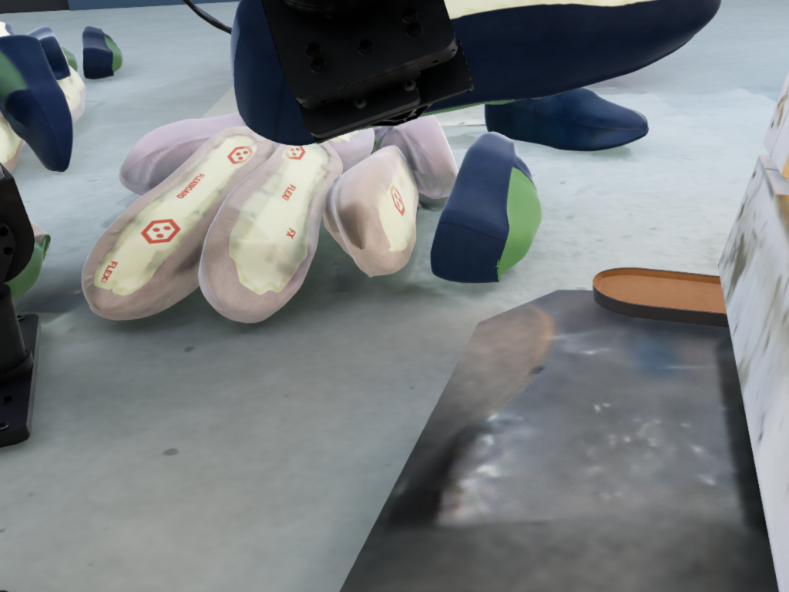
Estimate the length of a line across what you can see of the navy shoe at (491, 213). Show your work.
Actual size ≈ 8.4 cm
Endpoints: (448, 196), (536, 232)
Size in the image = sqrt((536 - 448)^2 + (232 - 196)^2) = 95 px
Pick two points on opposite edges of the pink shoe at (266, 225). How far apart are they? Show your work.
Actual size ≈ 8.7 cm
Endpoints: (220, 207), (317, 245)
Size in the image = sqrt((317 - 220)^2 + (245 - 207)^2) = 104 px
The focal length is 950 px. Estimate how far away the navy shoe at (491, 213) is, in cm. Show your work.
Distance from the camera = focal length * actual size / size in the image = 950 * 8.4 / 95 = 84.0 cm
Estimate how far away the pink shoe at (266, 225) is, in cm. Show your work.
Distance from the camera = focal length * actual size / size in the image = 950 * 8.7 / 104 = 79.5 cm
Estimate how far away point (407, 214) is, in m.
0.864
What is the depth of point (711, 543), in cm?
38.1
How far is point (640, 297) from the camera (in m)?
0.565
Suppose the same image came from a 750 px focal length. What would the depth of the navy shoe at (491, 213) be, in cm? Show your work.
Distance from the camera = focal length * actual size / size in the image = 750 * 8.4 / 95 = 66.3 cm
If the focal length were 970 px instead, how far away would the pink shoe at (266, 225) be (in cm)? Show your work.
Distance from the camera = focal length * actual size / size in the image = 970 * 8.7 / 104 = 81.1 cm
